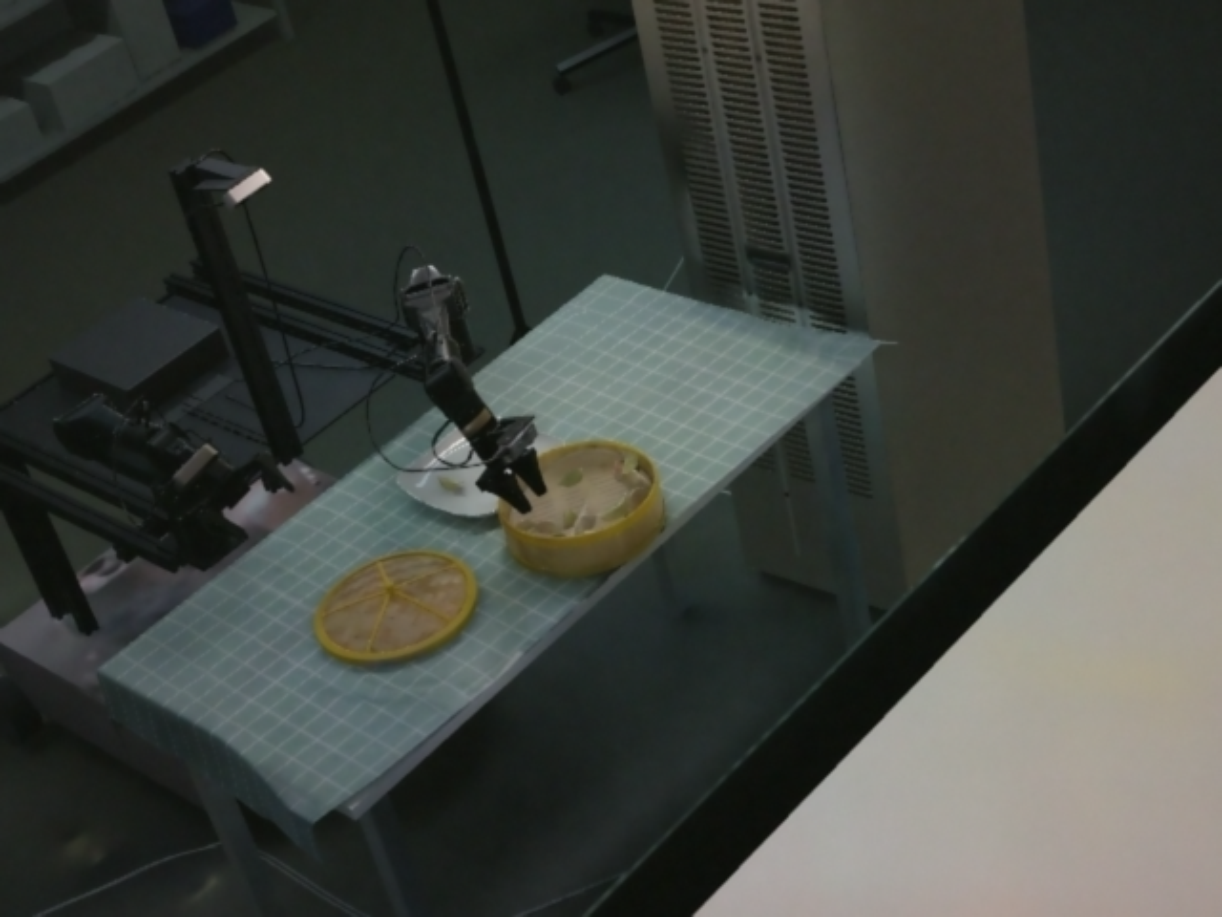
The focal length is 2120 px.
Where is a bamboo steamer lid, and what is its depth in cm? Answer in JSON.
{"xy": [382, 614], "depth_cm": 324.4}
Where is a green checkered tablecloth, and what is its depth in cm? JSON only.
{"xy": [230, 642], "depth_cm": 331.8}
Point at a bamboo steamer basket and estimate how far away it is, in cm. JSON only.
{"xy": [548, 554], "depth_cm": 326.1}
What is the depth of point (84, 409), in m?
3.559
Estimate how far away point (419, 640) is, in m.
3.201
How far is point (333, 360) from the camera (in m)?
3.969
